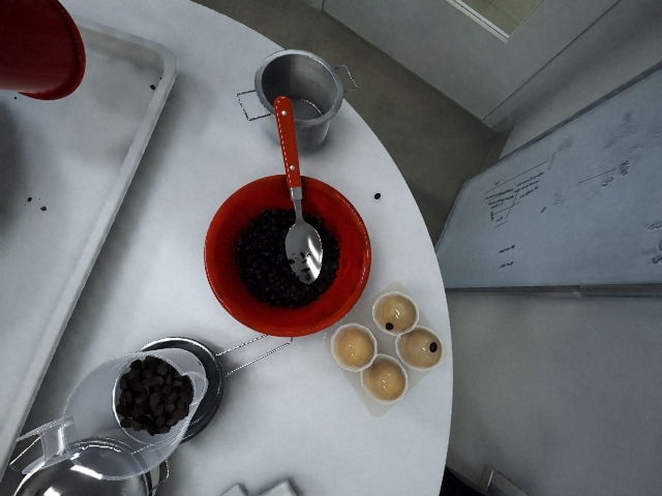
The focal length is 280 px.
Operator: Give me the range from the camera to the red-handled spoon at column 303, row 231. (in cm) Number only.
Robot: 31.3
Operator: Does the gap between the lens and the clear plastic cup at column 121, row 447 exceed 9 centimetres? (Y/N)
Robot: Y.
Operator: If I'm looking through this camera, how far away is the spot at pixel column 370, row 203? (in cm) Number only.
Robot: 36.8
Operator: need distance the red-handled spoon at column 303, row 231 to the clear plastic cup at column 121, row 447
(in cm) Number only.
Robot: 24.0
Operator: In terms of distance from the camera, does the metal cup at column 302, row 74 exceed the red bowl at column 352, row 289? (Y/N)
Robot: Y.
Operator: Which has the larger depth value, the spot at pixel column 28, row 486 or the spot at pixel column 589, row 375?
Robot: spot at pixel column 589, row 375
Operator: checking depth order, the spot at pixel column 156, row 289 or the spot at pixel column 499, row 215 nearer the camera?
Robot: spot at pixel column 156, row 289
